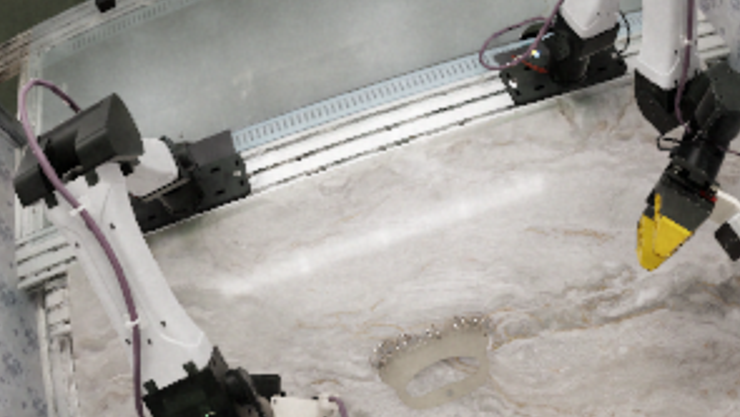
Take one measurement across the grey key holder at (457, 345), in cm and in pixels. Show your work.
Actual size ≈ 13.2 cm
Edges: (393, 386), (488, 339)
Size in the image = √((488 - 393)² + (386 - 339)²) = 106 px
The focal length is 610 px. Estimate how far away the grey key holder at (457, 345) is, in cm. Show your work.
Distance = focal length · actual size / size in the image = 610 · 13.2 / 106 = 76.0 cm
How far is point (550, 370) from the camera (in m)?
0.72
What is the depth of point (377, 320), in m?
0.77
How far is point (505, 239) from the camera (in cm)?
79.2
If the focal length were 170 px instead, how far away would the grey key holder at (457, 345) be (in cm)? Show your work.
Distance = focal length · actual size / size in the image = 170 · 13.2 / 106 = 21.2 cm
